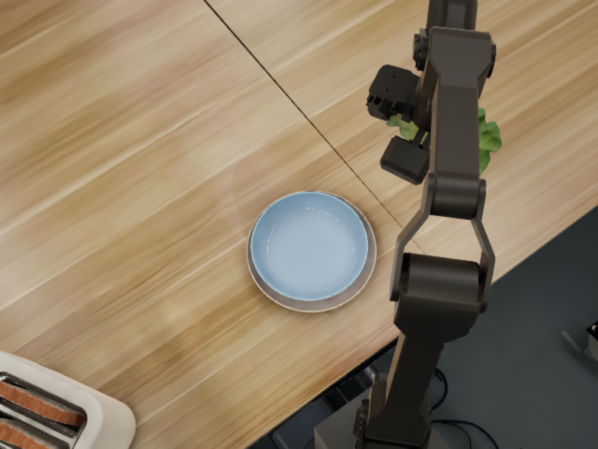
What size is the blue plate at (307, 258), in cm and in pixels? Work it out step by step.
Actual size ≈ 19.5 cm
Opposite edges: (250, 246), (367, 246)
Size in the image = 367 − 250 = 117 px
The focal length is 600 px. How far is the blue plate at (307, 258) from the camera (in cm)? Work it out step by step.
Depth = focal length × actual size / size in the image = 600 × 19.5 / 117 = 100.0 cm
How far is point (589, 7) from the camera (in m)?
1.224
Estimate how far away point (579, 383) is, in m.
1.658
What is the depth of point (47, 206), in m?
1.080
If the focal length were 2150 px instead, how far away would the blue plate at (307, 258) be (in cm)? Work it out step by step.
Depth = focal length × actual size / size in the image = 2150 × 19.5 / 117 = 358.3 cm
